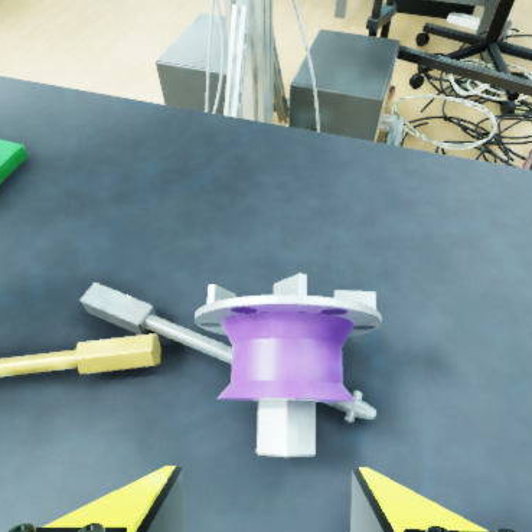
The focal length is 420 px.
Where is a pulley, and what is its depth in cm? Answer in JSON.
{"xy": [299, 332], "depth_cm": 14.3}
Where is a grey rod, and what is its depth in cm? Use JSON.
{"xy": [107, 304], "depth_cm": 19.8}
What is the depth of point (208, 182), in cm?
26.5
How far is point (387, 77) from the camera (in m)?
1.092
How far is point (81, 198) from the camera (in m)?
0.257
